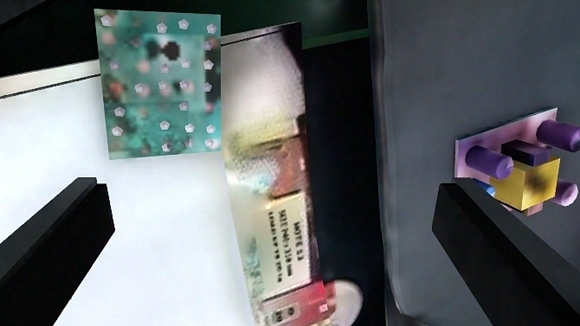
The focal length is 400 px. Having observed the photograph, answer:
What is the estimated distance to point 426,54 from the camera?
136 millimetres

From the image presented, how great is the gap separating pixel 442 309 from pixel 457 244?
12.5cm

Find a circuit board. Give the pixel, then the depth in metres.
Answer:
(151, 70), 0.140 metres

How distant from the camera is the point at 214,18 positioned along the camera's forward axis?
5.63 inches

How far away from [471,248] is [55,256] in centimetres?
7.2

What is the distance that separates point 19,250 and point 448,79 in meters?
0.136

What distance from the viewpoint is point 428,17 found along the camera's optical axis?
13.1cm

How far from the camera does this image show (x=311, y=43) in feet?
0.663

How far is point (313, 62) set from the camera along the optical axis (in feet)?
0.632

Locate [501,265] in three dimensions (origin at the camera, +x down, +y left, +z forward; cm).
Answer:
(1.6, -3.3, 6.4)

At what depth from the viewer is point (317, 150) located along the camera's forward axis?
0.210 meters

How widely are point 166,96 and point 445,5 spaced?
0.332 feet

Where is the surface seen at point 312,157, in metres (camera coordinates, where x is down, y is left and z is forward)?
(-0.003, -0.012, 0.211)

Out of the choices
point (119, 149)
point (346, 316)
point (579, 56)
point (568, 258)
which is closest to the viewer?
point (119, 149)

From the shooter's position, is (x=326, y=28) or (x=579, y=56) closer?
(x=579, y=56)

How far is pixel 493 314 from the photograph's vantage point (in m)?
0.067

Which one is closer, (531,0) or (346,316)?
(531,0)

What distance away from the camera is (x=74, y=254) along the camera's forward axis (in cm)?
7.1
